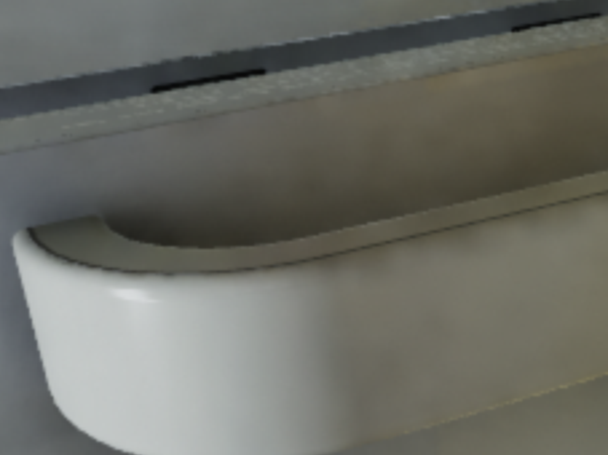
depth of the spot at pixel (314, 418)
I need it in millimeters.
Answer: 113mm
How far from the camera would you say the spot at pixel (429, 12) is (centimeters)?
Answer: 19.9cm
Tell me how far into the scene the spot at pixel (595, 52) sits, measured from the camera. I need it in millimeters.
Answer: 152mm
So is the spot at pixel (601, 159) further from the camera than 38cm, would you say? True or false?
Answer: False
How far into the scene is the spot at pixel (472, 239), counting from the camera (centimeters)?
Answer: 11.2cm
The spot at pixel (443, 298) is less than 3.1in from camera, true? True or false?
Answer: False
